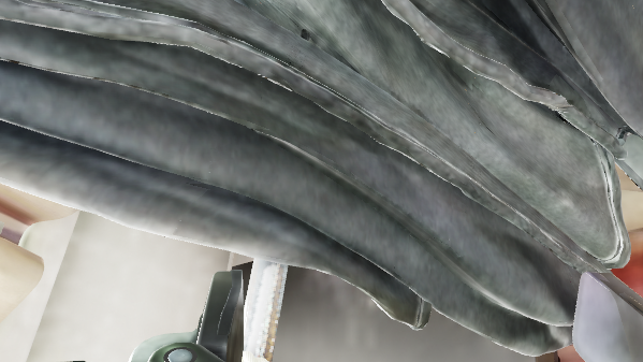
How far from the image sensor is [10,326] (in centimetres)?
108.4

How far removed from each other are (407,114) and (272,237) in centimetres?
12.1

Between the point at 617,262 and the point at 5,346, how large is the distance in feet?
3.318

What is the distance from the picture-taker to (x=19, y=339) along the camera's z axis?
1.090 meters

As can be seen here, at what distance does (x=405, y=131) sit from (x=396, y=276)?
11.2 cm

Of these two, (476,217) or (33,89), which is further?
(476,217)

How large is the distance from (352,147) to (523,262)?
0.175 meters

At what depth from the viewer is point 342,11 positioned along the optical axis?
0.383 m

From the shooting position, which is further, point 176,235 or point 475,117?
point 475,117

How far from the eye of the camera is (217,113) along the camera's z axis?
0.323 m

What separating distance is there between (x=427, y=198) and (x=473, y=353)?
37.1 centimetres

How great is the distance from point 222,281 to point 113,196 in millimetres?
198

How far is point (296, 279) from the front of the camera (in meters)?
0.966

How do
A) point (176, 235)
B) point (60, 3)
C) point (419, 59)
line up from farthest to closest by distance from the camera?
point (419, 59), point (176, 235), point (60, 3)

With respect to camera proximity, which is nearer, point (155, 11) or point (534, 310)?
point (155, 11)

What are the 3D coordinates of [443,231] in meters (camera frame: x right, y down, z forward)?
(0.083, 0.034, 0.412)

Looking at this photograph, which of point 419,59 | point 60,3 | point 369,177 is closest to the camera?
point 60,3

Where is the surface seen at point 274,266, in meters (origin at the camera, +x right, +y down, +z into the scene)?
(-0.029, 0.052, 0.361)

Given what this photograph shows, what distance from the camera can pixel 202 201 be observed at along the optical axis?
0.342 metres

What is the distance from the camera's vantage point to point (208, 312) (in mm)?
127

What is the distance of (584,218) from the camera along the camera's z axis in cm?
50.6

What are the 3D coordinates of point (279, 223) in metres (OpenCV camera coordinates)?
(-0.025, 0.026, 0.363)

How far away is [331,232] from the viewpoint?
39.2 centimetres
